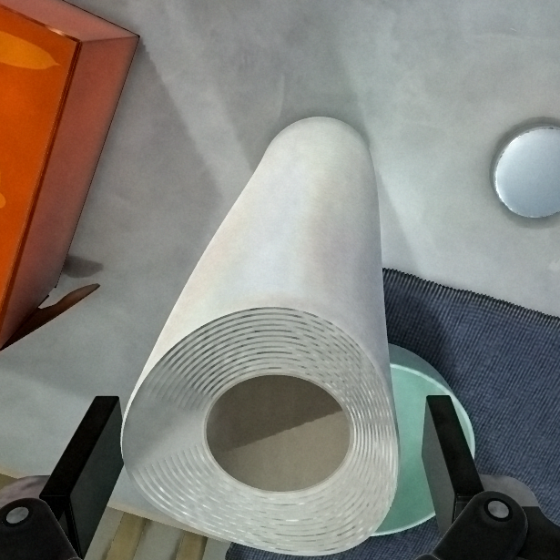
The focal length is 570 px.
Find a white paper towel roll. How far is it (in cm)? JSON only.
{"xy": [265, 443], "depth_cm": 17.8}
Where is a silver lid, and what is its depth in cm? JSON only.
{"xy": [516, 177], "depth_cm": 38.8}
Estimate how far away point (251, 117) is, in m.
0.389
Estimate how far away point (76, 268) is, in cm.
43.2
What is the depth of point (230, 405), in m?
0.180
